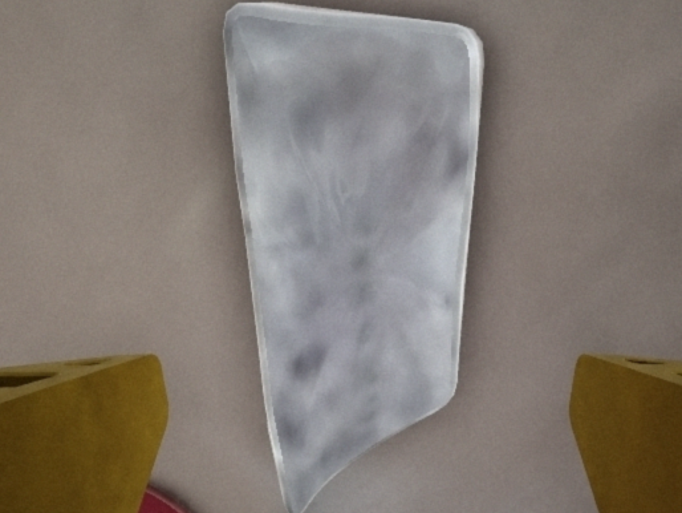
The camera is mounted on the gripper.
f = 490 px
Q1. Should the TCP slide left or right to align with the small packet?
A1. Left.

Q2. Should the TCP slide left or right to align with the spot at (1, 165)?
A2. Left.

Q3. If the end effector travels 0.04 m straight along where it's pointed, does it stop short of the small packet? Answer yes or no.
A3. No.

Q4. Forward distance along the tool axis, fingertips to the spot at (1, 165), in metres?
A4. 0.052 m.

